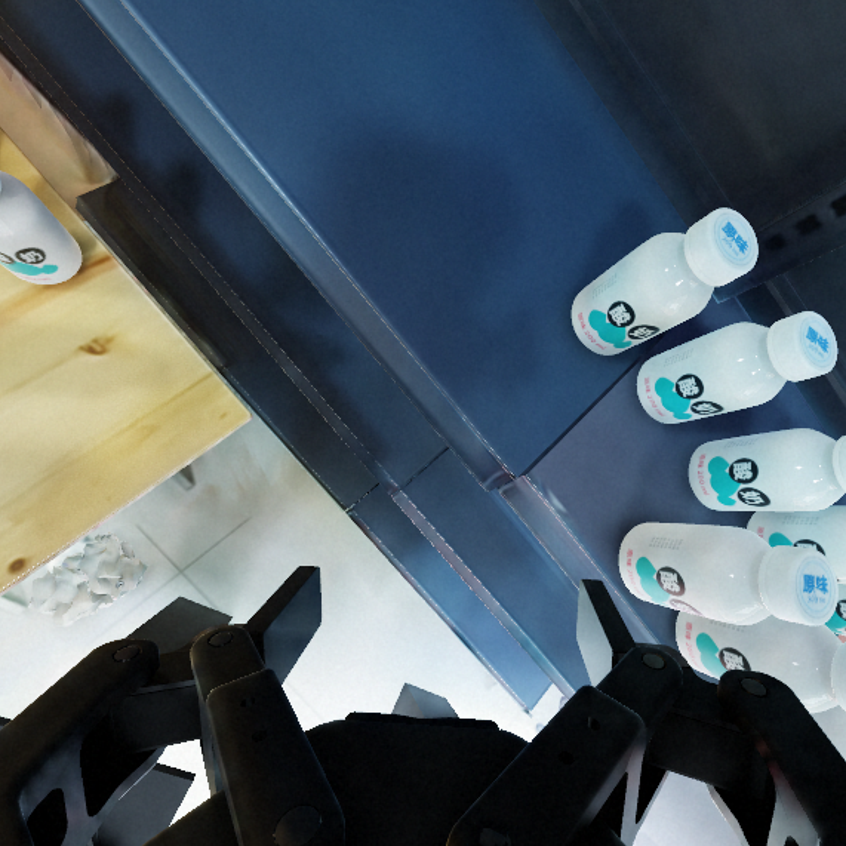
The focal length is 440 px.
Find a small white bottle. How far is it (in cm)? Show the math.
Location: (664, 265)
Edge pixels: (640, 245), (689, 318)
Apparent size = sqrt((689 - 640)**2 + (318 - 245)**2) = 88 px
True size ~ 5.6 cm
Depth = focal length * true size / apparent size = 440 * 5.6 / 88 = 28.0 cm
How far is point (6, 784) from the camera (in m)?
0.067
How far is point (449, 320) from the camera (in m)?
0.316
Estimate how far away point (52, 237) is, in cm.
36.9
